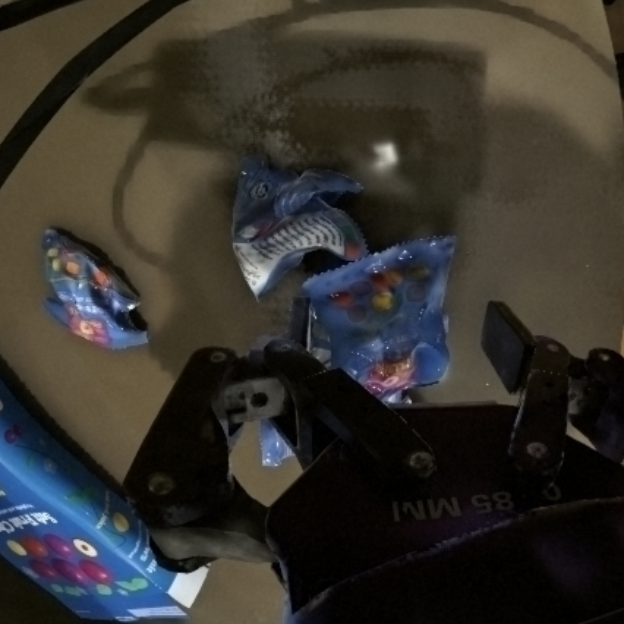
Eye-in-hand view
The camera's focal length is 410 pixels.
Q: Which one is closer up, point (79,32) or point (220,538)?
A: Point (220,538)
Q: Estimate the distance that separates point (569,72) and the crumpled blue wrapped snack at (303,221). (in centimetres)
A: About 15.0 centimeters
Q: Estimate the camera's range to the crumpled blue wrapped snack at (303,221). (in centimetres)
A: About 16.5 centimeters
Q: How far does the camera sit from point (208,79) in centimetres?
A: About 15.9 centimeters
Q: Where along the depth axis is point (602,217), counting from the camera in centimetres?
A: About 17.6 centimeters
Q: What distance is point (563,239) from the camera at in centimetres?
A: About 18.3 centimeters
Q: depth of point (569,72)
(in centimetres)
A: About 14.6 centimeters
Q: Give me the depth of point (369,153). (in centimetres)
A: About 17.1 centimeters
